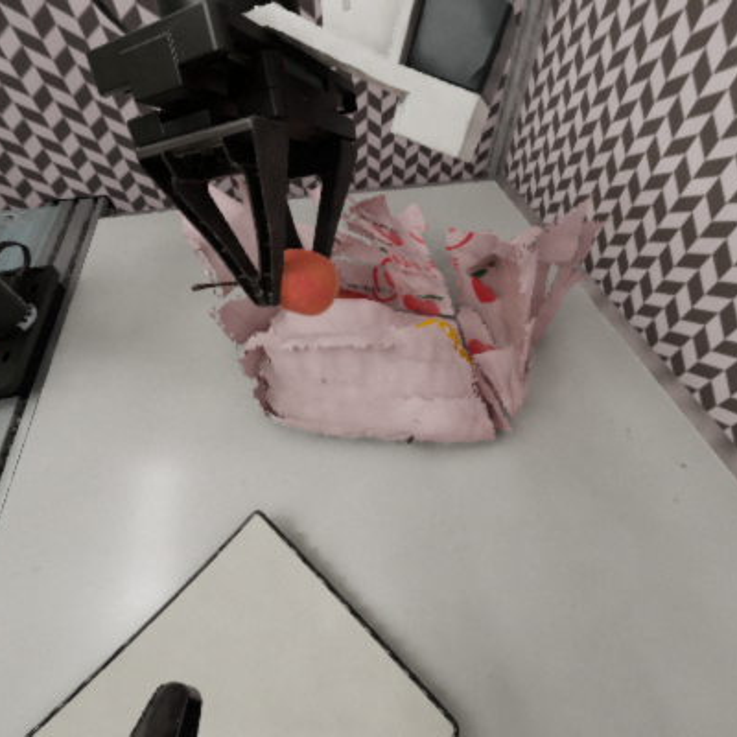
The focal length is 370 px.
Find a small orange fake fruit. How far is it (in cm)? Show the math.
Location: (310, 271)
Edges: (305, 314), (313, 252)
Span in the image = sqrt((313 - 305)^2 + (314 - 252)^2) = 63 px
True span ≈ 3.1 cm
Distance from the camera = focal length * true span / span in the image = 370 * 3.1 / 63 = 18.2 cm
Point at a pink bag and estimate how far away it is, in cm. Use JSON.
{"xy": [354, 352], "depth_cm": 33.6}
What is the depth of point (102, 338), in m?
0.456
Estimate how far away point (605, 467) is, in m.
0.384
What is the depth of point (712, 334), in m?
0.421
